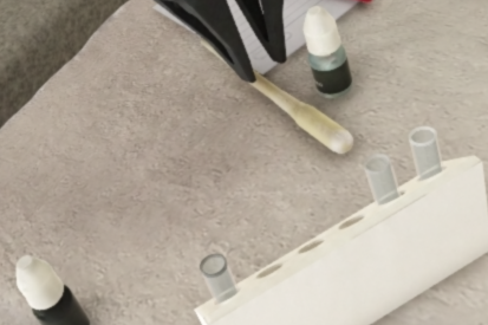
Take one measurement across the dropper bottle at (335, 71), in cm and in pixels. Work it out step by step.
True size ≈ 2.2 cm
Edges: (313, 78), (349, 68)
Size in pixels = √((349 - 313)² + (78 - 68)²) = 37 px
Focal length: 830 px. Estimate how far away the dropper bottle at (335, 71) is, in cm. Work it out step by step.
Distance from the camera = focal length · true size / size in pixels = 830 · 2.2 / 37 = 49.4 cm
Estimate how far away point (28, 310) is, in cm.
45.6
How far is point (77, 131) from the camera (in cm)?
55.7
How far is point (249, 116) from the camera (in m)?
0.511
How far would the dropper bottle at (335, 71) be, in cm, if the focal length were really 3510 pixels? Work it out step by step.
Distance from the camera = focal length · true size / size in pixels = 3510 · 2.2 / 37 = 208.7 cm
